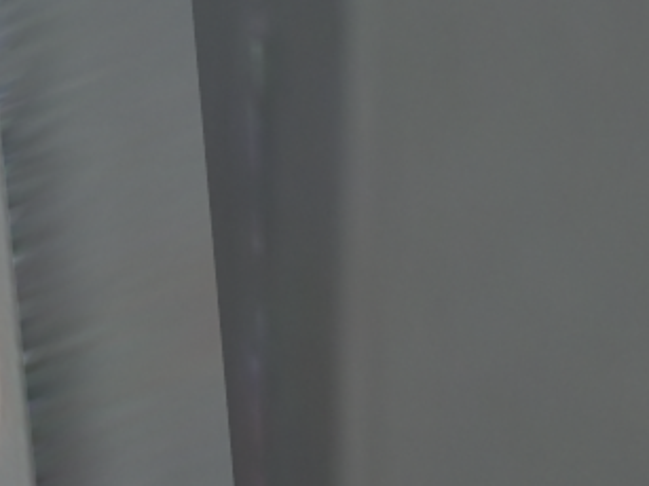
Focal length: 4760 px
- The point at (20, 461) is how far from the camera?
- approx. 23 inches
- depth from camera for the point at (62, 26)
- approx. 23 inches
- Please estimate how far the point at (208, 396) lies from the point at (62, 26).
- approx. 2 inches
